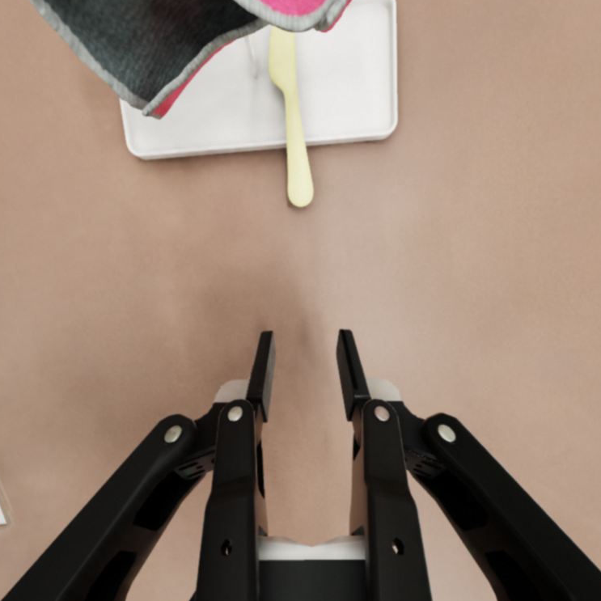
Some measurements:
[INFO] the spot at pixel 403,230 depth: 19.7 centimetres
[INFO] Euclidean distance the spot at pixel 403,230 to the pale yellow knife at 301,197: 10.3 centimetres
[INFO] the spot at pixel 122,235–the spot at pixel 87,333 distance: 11.2 centimetres
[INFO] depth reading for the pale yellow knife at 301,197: 18.0 centimetres
